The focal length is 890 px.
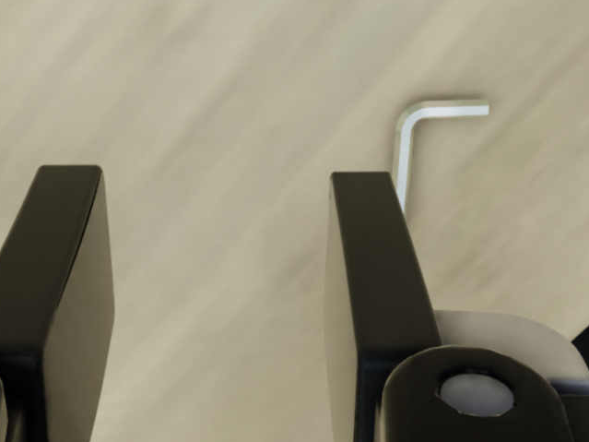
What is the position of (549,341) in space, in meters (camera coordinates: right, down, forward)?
(0.021, 0.010, 0.076)

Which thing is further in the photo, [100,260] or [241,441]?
[241,441]

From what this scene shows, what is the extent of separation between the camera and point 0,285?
76 millimetres

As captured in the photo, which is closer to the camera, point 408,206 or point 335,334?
point 335,334

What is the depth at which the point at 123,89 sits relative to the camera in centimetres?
16.2

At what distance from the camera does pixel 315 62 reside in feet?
0.533

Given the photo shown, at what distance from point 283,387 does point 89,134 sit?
0.223 ft

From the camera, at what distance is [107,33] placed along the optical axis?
15.8 cm

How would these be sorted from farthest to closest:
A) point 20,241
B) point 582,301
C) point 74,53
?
point 582,301
point 74,53
point 20,241

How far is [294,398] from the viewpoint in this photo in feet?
0.630

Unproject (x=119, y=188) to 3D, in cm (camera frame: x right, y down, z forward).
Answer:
(-3.4, -0.6, 17.0)

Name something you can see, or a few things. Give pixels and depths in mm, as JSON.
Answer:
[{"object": "hex key", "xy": [424, 112], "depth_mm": 164}]

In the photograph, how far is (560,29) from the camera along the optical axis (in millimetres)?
163

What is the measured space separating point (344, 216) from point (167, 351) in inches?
4.10

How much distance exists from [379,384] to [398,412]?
11 millimetres

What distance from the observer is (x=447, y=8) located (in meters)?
0.160

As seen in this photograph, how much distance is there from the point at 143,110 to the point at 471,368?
113 millimetres

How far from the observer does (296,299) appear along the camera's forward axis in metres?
0.182
